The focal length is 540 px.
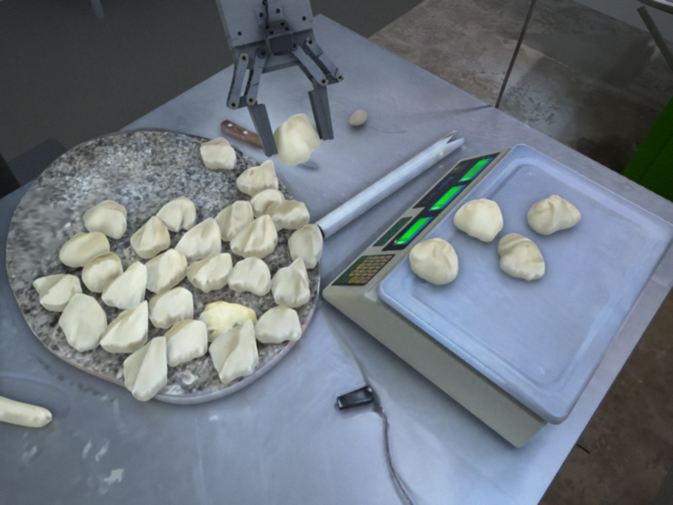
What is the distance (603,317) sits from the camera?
1.986 feet

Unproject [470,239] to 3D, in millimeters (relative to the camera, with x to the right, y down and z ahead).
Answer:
(164, -16, 662)

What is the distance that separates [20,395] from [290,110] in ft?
1.96

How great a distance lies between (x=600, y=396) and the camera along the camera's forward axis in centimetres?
66.7

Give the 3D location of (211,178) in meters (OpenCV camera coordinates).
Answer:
(-0.190, -0.112, 0.823)

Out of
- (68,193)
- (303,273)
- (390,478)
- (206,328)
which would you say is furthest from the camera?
(68,193)

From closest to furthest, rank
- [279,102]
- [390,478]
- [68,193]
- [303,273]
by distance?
[390,478], [303,273], [68,193], [279,102]

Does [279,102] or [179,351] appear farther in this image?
[279,102]

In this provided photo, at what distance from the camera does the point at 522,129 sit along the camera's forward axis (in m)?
0.95

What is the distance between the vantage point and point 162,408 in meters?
0.63

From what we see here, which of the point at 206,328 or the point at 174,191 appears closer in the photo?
the point at 206,328

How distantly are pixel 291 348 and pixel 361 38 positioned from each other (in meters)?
0.69

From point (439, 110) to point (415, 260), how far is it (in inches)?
17.70

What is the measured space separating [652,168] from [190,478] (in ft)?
5.24

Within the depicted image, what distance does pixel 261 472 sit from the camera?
1.959ft

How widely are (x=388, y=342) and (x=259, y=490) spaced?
0.22 metres

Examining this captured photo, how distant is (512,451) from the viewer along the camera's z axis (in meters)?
0.62

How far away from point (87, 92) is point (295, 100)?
64.47 inches

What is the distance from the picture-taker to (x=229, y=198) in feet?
2.63

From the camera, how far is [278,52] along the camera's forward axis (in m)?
0.55

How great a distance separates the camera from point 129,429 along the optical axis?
0.62m

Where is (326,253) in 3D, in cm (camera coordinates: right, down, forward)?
(-1.4, 0.1, 77.4)
